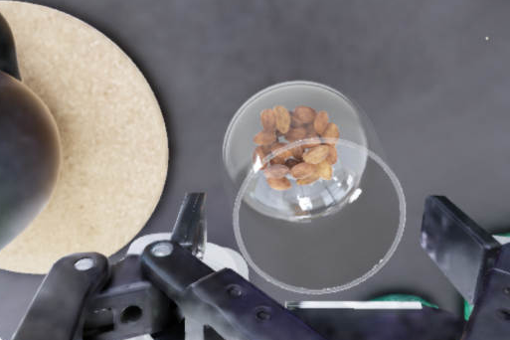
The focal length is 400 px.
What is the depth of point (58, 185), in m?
0.261
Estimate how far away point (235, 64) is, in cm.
25.2
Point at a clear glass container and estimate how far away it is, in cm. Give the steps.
Pixel: (332, 247)
Endpoints: (261, 89), (352, 286)
Size in pixels = √((352 − 261)² + (286 − 89)²) = 217 px
True size ≈ 10.4 cm
Distance = focal length × true size / size in pixels = 400 × 10.4 / 217 = 19.2 cm
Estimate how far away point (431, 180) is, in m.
0.273
